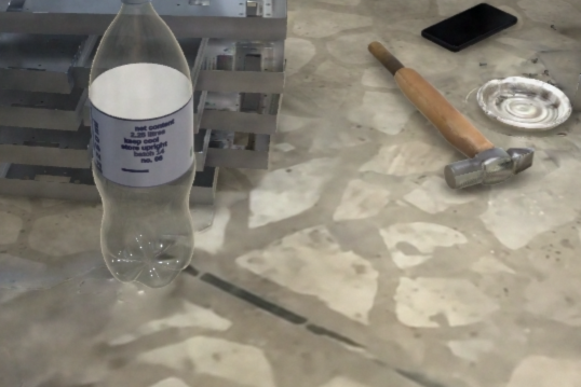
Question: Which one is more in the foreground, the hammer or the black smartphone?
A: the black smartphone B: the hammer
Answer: B: the hammer

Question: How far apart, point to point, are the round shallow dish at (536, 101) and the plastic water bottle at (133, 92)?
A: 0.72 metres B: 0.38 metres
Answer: A: 0.72 metres

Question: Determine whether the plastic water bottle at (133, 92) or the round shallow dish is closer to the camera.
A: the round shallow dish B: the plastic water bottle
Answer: B: the plastic water bottle

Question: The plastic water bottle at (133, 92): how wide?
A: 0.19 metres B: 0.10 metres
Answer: B: 0.10 metres

